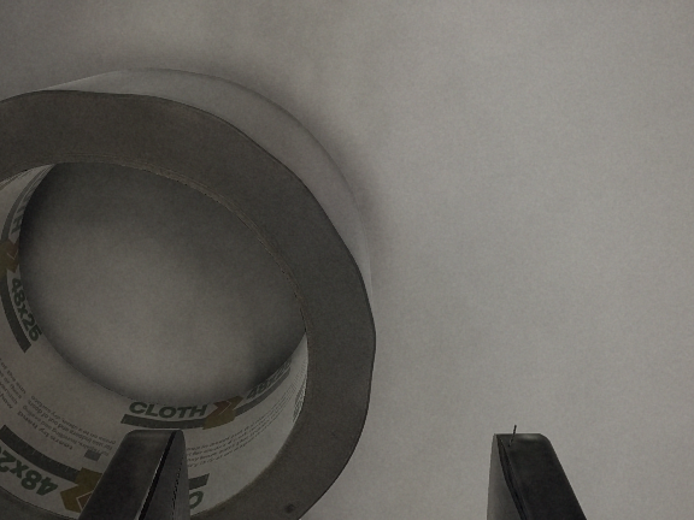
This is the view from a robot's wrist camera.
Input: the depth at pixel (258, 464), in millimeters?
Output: Somewhere near 154 mm.
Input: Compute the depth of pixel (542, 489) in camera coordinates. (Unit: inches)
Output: That's 3.2 in.
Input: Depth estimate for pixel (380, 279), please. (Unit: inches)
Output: Roughly 7.4 in from the viewpoint.
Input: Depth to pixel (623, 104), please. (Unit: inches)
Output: 6.8 in.
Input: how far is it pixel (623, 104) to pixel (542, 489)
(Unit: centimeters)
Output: It comes to 12.1 cm.
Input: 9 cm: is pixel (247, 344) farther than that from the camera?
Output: yes
